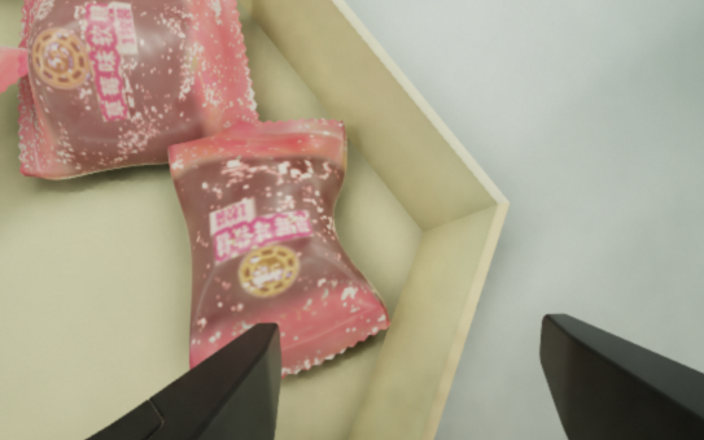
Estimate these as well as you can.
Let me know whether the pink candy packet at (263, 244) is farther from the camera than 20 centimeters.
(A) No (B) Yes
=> A
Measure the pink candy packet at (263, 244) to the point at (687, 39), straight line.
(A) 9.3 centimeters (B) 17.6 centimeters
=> B
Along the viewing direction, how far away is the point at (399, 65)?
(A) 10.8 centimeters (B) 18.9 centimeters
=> B
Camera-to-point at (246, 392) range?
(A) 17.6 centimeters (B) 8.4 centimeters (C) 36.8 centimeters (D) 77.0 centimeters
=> B
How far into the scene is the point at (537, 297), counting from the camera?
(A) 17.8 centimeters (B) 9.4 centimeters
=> A
